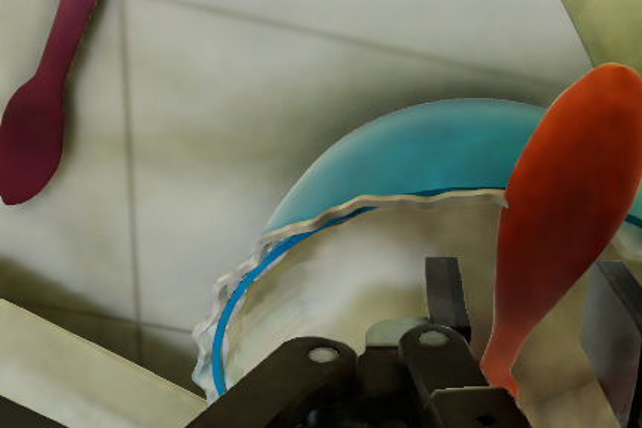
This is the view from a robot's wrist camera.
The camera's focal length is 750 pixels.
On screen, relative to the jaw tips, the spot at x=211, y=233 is higher.
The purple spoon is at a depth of 18 cm.
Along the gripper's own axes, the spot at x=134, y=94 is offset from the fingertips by 9 cm left, 4 cm up and 3 cm forward.
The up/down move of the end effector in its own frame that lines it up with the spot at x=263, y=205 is 1 cm up.
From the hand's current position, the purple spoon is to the left.
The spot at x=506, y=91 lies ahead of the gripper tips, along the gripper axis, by 2 cm.
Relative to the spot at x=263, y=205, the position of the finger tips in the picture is lower.
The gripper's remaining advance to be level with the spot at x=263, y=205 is 4 cm.
